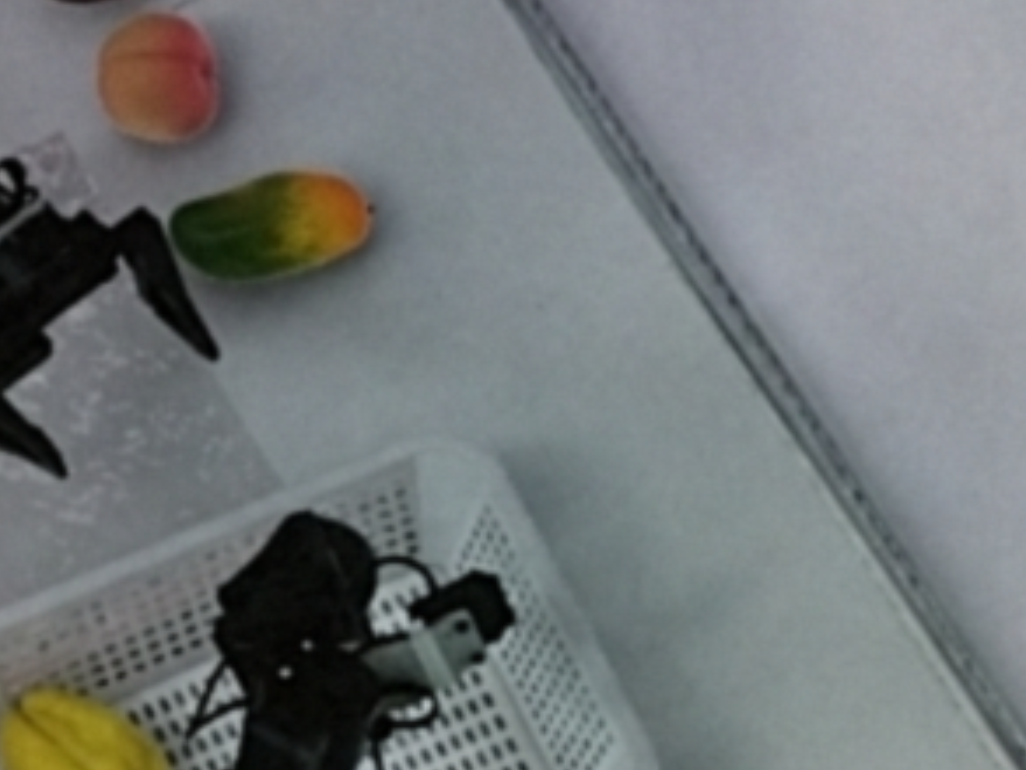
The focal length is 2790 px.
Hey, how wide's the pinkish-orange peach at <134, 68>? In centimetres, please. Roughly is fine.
7 cm.
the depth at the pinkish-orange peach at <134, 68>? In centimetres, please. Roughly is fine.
172 cm.
